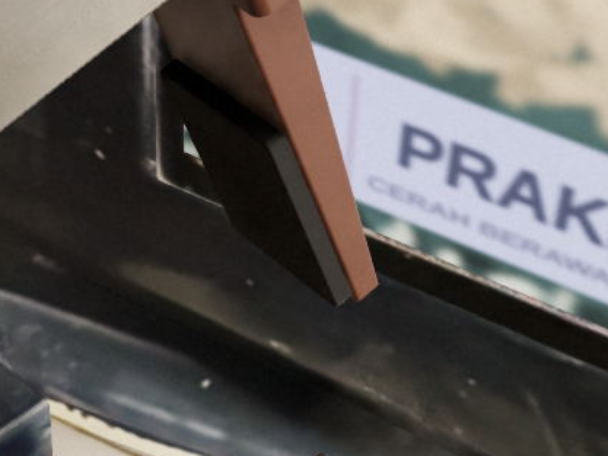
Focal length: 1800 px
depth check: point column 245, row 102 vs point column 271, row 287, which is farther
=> point column 271, row 287
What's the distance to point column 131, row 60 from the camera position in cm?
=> 59
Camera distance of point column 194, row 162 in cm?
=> 57
